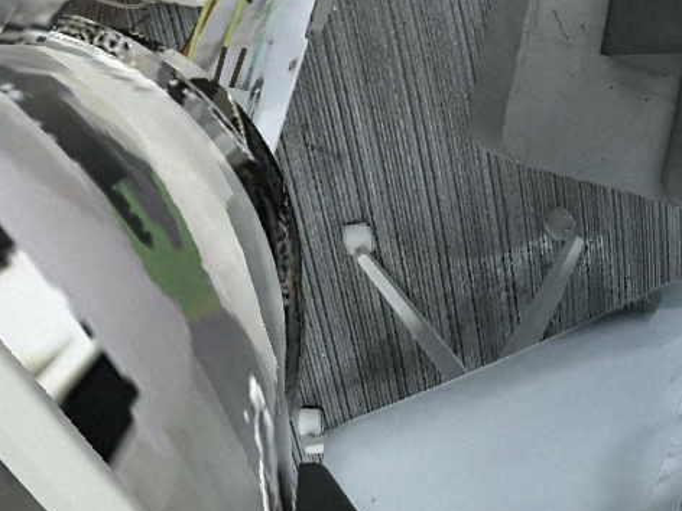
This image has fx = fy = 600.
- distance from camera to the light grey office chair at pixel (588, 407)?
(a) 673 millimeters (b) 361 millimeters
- (a) 673 millimeters
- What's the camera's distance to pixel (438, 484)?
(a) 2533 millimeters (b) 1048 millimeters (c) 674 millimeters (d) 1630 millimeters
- (c) 674 millimeters
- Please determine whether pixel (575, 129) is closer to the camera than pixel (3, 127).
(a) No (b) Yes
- (a) No
